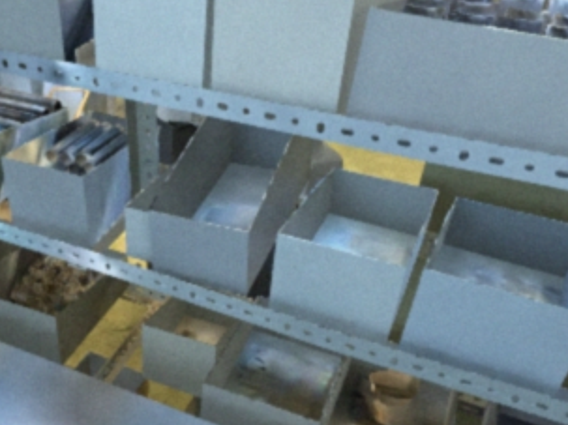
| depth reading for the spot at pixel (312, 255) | 32 inches |
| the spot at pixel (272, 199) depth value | 35 inches |
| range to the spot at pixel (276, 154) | 43 inches |
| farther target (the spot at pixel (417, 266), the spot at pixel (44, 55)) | the spot at pixel (417, 266) |
